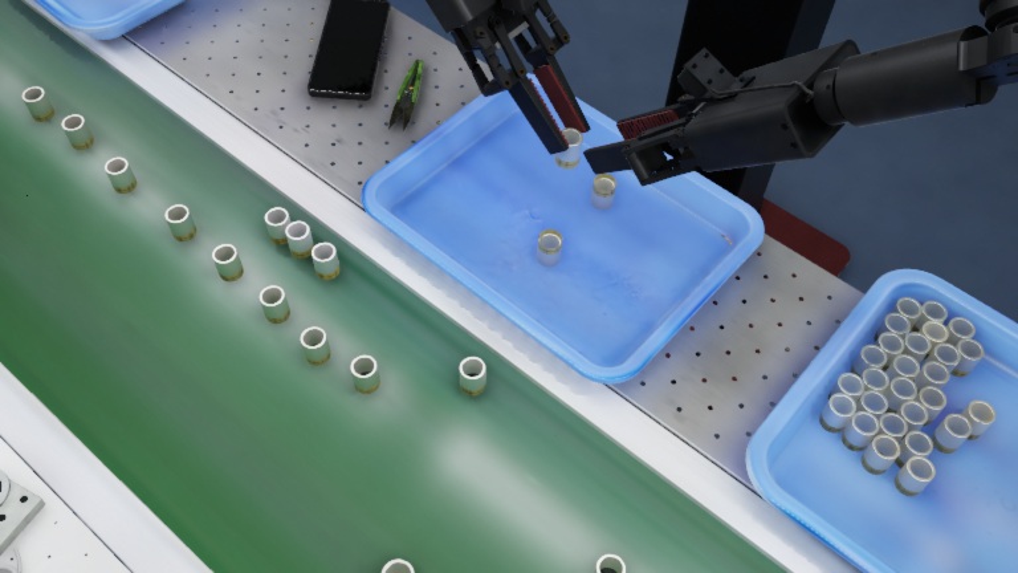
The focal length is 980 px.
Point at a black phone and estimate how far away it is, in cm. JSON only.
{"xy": [354, 76], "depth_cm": 108.7}
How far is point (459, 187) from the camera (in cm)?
100.6
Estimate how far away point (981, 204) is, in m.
2.003
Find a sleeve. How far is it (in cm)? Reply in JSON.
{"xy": [548, 254], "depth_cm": 93.3}
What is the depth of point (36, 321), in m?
0.912
